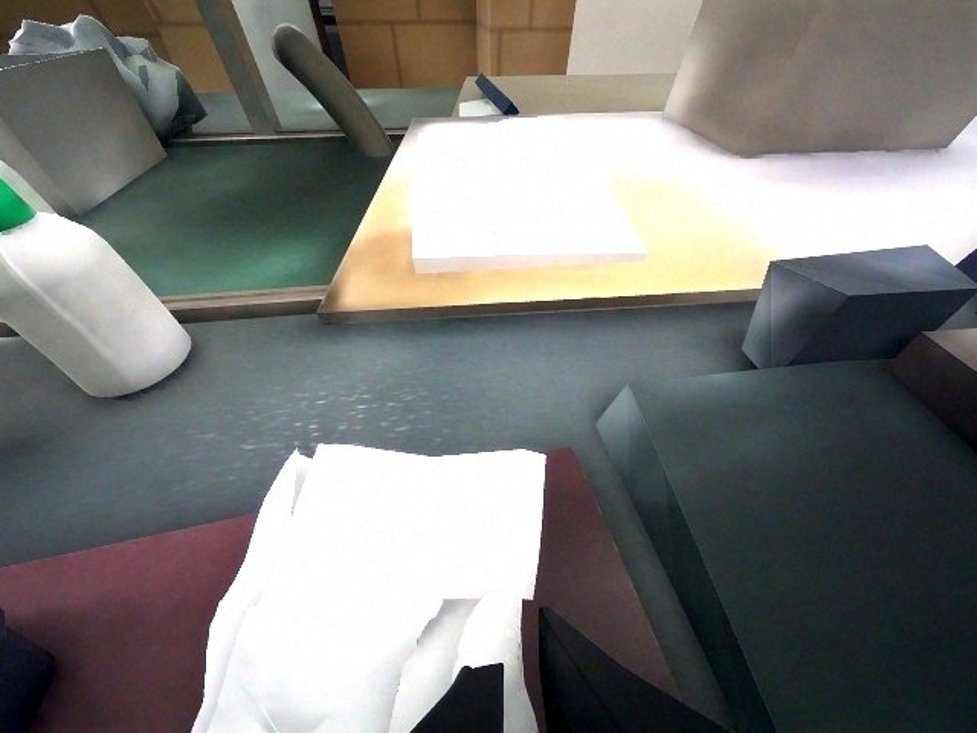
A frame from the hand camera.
**Question:** How far past the fingertips, in the pointing direction, is the metal rail at (281, 298)?
**Answer:** Roughly 0.170 metres.

**Question:** In this picture, the white squeeze bottle at (86, 338) is left of the gripper or right?
**Answer:** Left, no doubt.

**Question:** Should the end effector go left or right so it's aligned with the metal rail at (281, 298)?
**Answer:** Pretty sure it's left.

